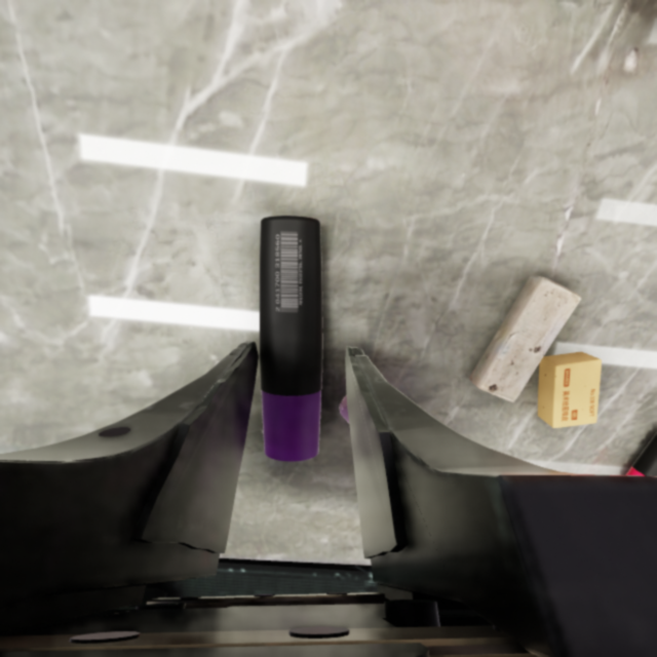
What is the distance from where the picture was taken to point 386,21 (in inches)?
5.14

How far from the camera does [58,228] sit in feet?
0.48

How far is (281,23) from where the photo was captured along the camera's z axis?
0.13 m

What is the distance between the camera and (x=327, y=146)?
14.1cm

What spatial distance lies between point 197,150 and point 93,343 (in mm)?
97

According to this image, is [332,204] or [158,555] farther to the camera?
[332,204]

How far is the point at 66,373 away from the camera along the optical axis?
16.2 cm

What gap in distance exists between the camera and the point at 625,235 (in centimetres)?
15.5

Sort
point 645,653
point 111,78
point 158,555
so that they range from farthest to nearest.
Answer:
point 111,78 → point 158,555 → point 645,653

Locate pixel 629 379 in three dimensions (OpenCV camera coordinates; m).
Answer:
(0.149, 0.025, 0.173)

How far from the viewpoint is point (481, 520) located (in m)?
0.04

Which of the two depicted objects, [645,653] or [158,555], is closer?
[645,653]

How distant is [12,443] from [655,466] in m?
0.31

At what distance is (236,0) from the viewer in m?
0.13

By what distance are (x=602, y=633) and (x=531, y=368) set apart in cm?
14.9

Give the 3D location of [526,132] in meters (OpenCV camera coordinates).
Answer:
(0.080, -0.080, 0.142)

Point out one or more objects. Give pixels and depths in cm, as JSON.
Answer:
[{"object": "yellow eraser", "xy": [571, 380], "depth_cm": 15.8}, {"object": "beige eraser", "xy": [543, 310], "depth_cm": 15.0}]

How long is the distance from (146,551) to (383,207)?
0.448ft
